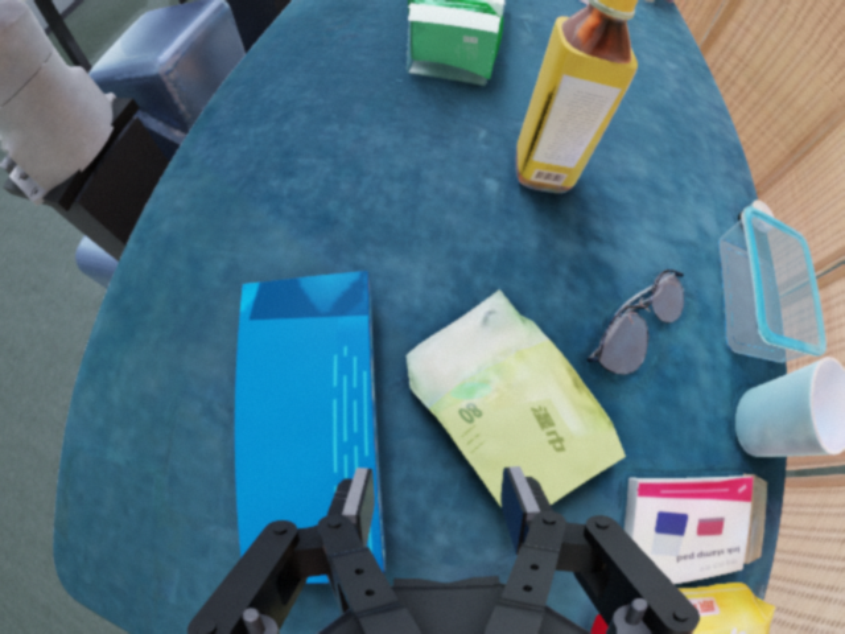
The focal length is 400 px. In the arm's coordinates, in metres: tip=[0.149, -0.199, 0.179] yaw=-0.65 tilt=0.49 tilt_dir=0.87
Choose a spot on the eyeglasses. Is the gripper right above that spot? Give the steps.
Eyeglasses: pixel (623, 337)
Spot straight below the gripper: (427, 473)
Error right in the picture ≈ 0.157 m
Error up in the picture ≈ 0.098 m
Picture right, in the arm's axes = (cos(yaw), sin(yaw)) = (cos(-0.65), sin(-0.65)) = (0.796, -0.605)
Picture up, in the arm's axes = (-sin(yaw), cos(yaw)) = (0.605, 0.796)
Move = error right × picture right + error up × picture up = 0.157 × (0.796, -0.605) + 0.098 × (0.605, 0.796) = (0.184, -0.017) m
Goal = tip + move = (0.149, -0.199) + (0.184, -0.017) = (0.333, -0.216) m
Length of the move = √(0.184² + (-0.017)²) = 0.185 m
Lined up (within 0.02 m)? 0.185 ≥ 0.02, so no
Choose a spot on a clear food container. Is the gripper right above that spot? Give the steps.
Clear food container: pixel (743, 342)
Spot straight below the gripper: (427, 473)
Error right in the picture ≈ 0.288 m
Error up in the picture ≈ 0.088 m
Picture right, in the arm's axes = (cos(yaw), sin(yaw)) = (cos(-0.65), sin(-0.65)) = (0.796, -0.605)
Picture up, in the arm's axes = (-sin(yaw), cos(yaw)) = (0.605, 0.796)
Move = error right × picture right + error up × picture up = 0.288 × (0.796, -0.605) + 0.088 × (0.605, 0.796) = (0.282, -0.104) m
Goal = tip + move = (0.149, -0.199) + (0.282, -0.104) = (0.431, -0.303) m
Length of the move = √(0.282² + (-0.104)²) = 0.301 m
Lined up (within 0.02 m)? 0.301 ≥ 0.02, so no
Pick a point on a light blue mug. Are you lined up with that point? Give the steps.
Light blue mug: pixel (812, 415)
Spot straight below the gripper: (427, 473)
Error right in the picture ≈ 0.279 m
Error up in the picture ≈ 0.011 m
Picture right, in the arm's axes = (cos(yaw), sin(yaw)) = (cos(-0.65), sin(-0.65)) = (0.796, -0.605)
Picture up, in the arm's axes = (-sin(yaw), cos(yaw)) = (0.605, 0.796)
Move = error right × picture right + error up × picture up = 0.279 × (0.796, -0.605) + 0.011 × (0.605, 0.796) = (0.229, -0.160) m
Goal = tip + move = (0.149, -0.199) + (0.229, -0.160) = (0.378, -0.359) m
Length of the move = √(0.229² + (-0.160)²) = 0.279 m
Lined up (within 0.02 m)? 0.279 ≥ 0.02, so no
